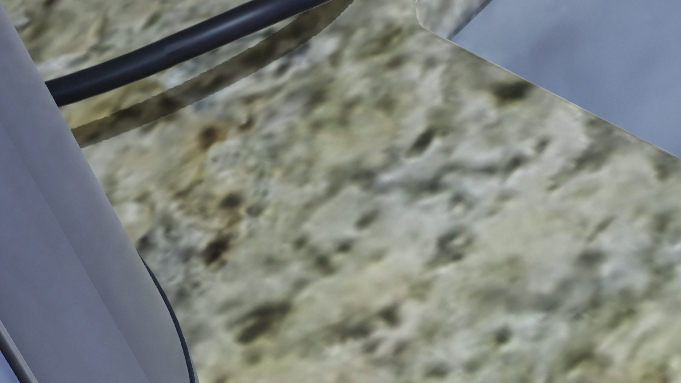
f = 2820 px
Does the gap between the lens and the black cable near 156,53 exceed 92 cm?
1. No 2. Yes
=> 1.
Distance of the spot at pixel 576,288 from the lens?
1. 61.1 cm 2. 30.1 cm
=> 1.
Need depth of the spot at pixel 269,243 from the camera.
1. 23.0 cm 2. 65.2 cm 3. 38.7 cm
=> 2.
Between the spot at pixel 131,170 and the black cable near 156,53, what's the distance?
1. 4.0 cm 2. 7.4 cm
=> 1.
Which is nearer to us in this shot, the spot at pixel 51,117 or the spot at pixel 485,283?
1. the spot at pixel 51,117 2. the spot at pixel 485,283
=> 1.
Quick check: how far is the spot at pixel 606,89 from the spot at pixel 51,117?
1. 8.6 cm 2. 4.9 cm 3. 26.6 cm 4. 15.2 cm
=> 3.
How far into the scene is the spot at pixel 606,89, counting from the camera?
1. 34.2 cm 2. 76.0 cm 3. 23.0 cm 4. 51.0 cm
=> 2.
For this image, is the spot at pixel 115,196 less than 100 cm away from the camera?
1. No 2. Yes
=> 2.
